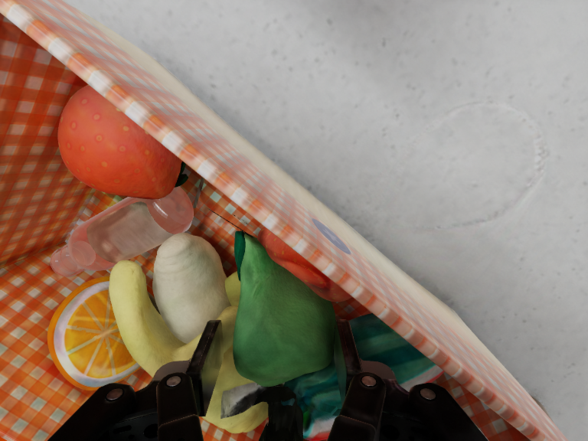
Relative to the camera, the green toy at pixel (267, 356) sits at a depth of 0.153 m.
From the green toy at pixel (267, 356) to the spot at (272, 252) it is 0.046 m.
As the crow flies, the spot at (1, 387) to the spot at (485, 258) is 0.258 m.
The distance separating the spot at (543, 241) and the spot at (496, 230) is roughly 0.025 m.
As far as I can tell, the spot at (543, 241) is 0.186 m from the camera.
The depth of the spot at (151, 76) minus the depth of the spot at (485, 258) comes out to -0.078 m.
